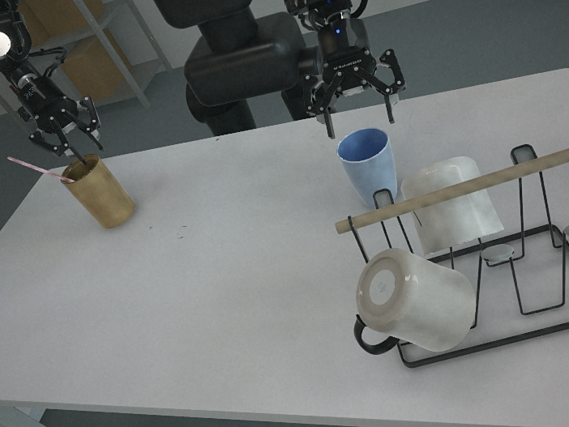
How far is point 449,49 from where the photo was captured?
7.688ft

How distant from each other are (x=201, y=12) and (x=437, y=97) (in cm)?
51.2

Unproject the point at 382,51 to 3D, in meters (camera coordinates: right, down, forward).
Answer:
(0.492, -0.811, 2.554)

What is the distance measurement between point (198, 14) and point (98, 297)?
1.984 ft

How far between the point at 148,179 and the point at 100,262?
0.226m

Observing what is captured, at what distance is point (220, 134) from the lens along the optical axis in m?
1.326

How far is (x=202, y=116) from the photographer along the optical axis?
4.258ft

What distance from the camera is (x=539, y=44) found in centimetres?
212.5

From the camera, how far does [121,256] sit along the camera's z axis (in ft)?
3.119

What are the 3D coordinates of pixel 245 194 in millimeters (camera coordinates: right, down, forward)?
(-71, -36, 942)

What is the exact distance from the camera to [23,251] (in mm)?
1092

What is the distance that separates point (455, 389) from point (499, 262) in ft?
0.571

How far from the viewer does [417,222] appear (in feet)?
1.888

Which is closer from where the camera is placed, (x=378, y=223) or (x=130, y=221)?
(x=378, y=223)

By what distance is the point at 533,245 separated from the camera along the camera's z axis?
647 mm

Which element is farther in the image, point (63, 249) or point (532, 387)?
point (63, 249)
